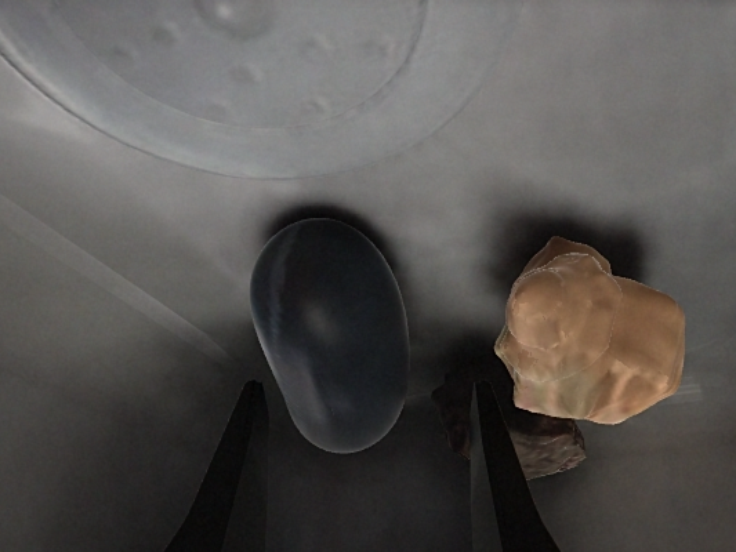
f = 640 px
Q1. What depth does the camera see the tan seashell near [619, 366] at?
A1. 94 millimetres

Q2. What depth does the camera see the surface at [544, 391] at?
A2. 96 millimetres

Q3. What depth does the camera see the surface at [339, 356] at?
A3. 98 millimetres

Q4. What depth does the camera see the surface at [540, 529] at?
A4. 98 millimetres

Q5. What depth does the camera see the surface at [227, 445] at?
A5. 111 millimetres

